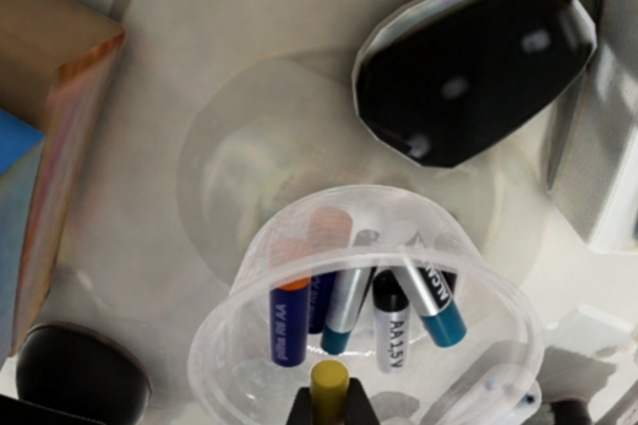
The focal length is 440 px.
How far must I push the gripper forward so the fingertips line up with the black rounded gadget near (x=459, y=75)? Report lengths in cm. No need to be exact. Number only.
3
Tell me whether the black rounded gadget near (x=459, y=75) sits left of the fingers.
nope
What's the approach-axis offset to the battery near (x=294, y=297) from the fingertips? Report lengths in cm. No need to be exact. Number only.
3
